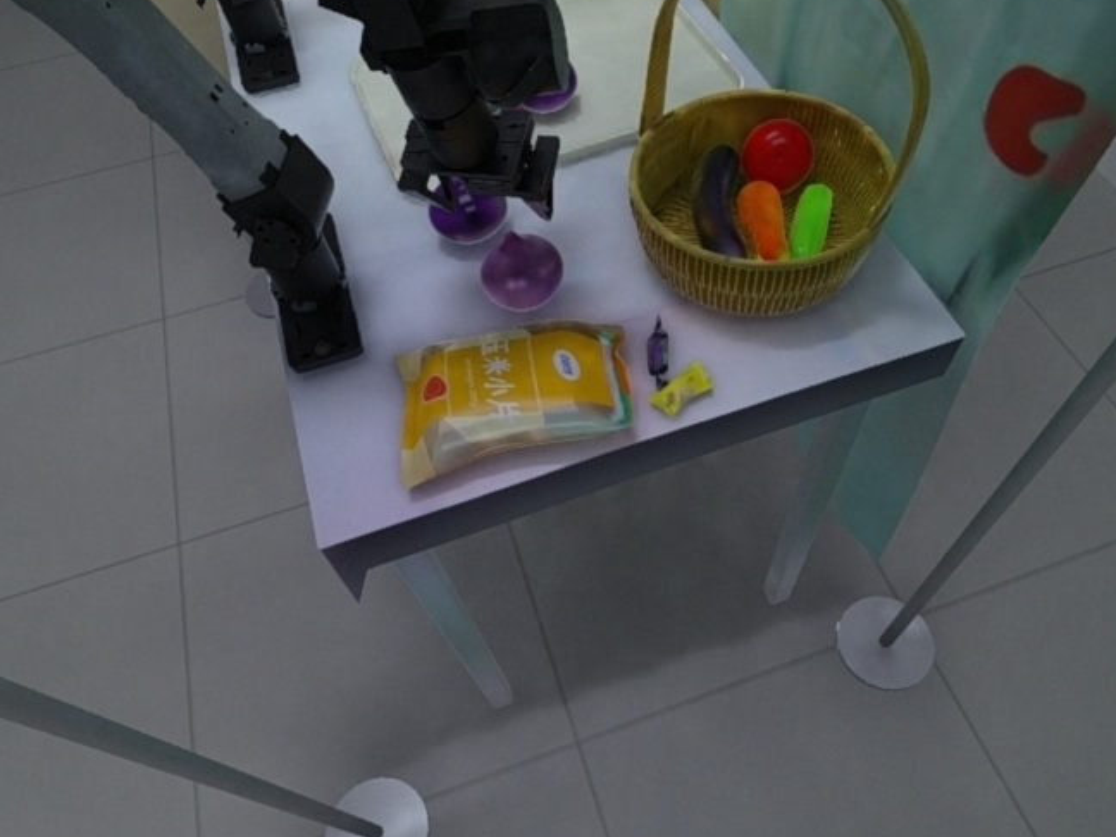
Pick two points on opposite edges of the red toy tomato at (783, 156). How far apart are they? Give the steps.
True span ≈ 7.1 cm
Edge pixels: (746, 141), (811, 167)
Apparent span = sqrt((811 - 746)^2 + (167 - 141)^2) = 70 px
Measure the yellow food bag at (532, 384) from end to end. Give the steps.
True span ≈ 19.9 cm
Edge pixels: (405, 420), (622, 359)
Apparent span = sqrt((622 - 405)^2 + (420 - 359)^2) = 225 px
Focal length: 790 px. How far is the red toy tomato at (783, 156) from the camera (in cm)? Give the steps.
Distance = focal length * true span / apparent span = 790 * 7.1 / 70 = 80.1 cm
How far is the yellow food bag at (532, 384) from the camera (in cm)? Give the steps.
Distance = focal length * true span / apparent span = 790 * 19.9 / 225 = 69.9 cm
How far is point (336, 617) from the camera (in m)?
1.40
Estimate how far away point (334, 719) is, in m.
1.31
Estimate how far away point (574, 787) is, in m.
1.24
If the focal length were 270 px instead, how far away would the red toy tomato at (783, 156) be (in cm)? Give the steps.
Distance = focal length * true span / apparent span = 270 * 7.1 / 70 = 27.4 cm
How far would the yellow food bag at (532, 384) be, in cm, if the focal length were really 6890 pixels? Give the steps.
Distance = focal length * true span / apparent span = 6890 * 19.9 / 225 = 609.4 cm
